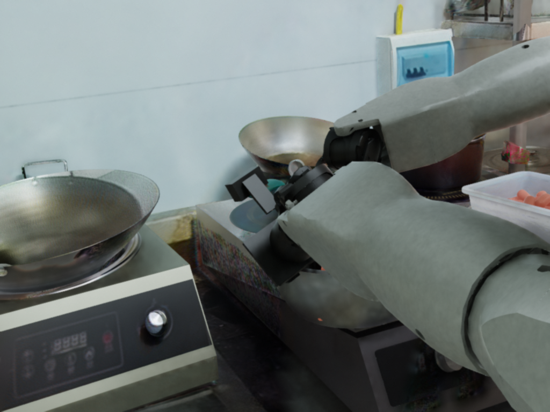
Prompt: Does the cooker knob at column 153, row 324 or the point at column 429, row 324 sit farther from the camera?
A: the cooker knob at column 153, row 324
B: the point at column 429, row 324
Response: A

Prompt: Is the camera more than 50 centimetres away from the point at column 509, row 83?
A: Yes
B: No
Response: A

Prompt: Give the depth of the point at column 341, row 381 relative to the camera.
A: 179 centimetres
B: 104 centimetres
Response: B

